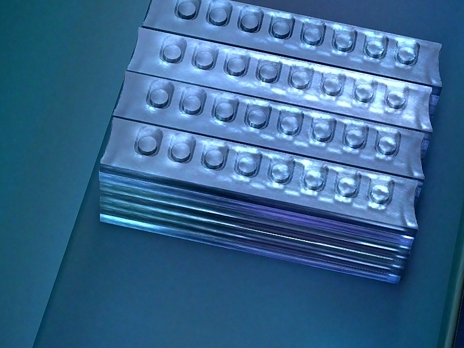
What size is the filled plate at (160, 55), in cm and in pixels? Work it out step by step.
Physical size ≈ 18.4 cm
Edges: (135, 45), (428, 113)
Size in the image = sqrt((428 - 135)^2 + (113 - 45)^2) = 301 px
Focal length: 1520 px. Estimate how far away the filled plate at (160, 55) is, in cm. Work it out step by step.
Distance from the camera = focal length * physical size / size in the image = 1520 * 18.4 / 301 = 92.9 cm
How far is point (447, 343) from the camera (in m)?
0.924
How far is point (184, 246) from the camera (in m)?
0.939
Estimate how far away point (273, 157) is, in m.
0.898
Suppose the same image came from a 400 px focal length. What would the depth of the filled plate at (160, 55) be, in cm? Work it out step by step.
Distance from the camera = focal length * physical size / size in the image = 400 * 18.4 / 301 = 24.5 cm
